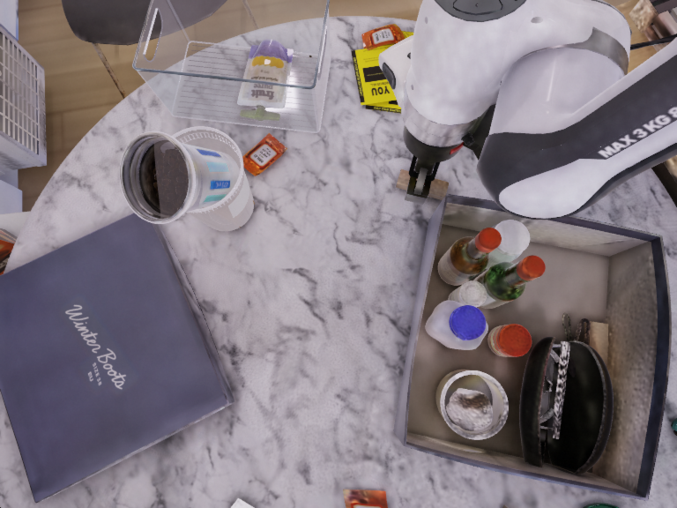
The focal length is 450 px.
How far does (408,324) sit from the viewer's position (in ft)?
2.132

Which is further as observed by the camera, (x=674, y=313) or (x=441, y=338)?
(x=674, y=313)

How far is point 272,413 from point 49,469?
29.5 cm

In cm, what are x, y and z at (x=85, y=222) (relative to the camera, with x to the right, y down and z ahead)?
(-39.2, -4.8, 69.9)

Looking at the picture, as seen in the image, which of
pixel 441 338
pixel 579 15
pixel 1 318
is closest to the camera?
pixel 579 15

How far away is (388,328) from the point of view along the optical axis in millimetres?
649

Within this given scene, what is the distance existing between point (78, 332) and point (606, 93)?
0.671 metres

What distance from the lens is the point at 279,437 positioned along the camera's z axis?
2.032 feet

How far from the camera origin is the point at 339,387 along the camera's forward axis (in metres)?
0.632

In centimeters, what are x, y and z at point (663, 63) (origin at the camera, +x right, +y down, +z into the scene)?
(17.5, -10.2, 24.4)

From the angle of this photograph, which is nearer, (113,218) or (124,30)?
(113,218)

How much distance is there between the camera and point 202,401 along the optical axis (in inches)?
23.86

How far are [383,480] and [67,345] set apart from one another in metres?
0.471

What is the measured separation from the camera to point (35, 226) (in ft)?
2.296

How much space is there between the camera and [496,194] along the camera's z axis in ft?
1.201

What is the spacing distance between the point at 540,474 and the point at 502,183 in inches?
14.08

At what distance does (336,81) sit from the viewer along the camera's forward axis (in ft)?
2.441
